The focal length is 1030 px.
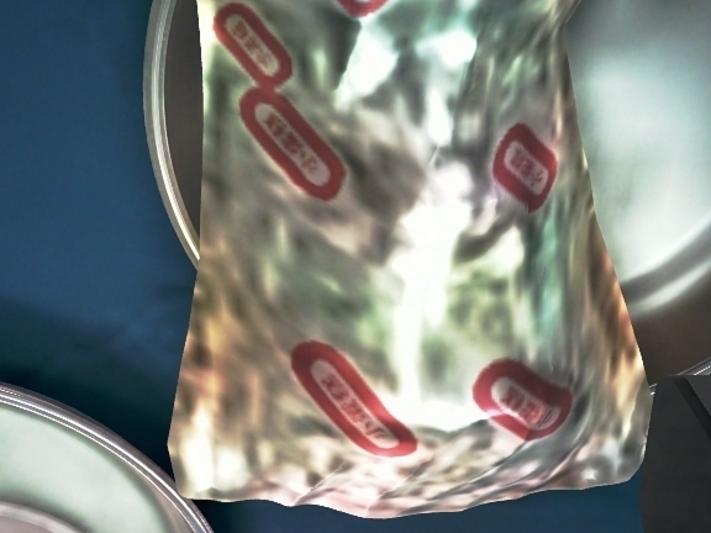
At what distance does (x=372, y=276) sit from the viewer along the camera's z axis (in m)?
0.164

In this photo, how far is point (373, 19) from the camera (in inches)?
5.81

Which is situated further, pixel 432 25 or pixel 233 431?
pixel 233 431

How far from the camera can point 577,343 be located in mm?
182

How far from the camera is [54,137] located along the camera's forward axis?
200mm

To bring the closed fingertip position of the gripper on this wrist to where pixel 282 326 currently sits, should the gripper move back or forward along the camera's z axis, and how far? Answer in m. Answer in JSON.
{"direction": "forward", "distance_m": 0.050}

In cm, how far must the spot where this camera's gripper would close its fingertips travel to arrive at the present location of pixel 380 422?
4.8

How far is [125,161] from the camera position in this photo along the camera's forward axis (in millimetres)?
203

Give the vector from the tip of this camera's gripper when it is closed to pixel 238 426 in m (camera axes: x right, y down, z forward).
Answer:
(-0.017, 0.010, 0.065)

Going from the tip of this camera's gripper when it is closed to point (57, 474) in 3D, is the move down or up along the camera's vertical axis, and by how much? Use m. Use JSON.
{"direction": "down", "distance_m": 0.029}

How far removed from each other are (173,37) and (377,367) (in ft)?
0.216

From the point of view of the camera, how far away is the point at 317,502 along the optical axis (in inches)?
8.02

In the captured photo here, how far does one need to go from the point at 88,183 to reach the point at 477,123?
88 millimetres

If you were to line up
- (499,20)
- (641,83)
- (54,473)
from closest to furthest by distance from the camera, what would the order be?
(499,20) → (641,83) → (54,473)

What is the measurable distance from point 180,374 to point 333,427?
32mm

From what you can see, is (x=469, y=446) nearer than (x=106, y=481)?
Yes

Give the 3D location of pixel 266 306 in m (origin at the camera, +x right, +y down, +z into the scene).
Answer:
(-0.015, 0.007, 0.177)

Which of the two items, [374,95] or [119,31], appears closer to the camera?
[374,95]

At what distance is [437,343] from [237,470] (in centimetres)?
5.4

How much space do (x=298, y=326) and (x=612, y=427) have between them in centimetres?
6.8

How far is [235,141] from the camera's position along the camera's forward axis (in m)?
0.170

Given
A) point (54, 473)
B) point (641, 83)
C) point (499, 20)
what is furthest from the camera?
point (54, 473)

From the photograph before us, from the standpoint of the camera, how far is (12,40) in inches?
7.50

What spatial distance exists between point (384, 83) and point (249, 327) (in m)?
0.051

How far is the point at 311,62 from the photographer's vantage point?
0.513 ft

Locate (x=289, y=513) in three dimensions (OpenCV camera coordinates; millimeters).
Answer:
(-16, 60, 249)

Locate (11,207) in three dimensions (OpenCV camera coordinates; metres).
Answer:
(-0.070, -0.012, 0.207)
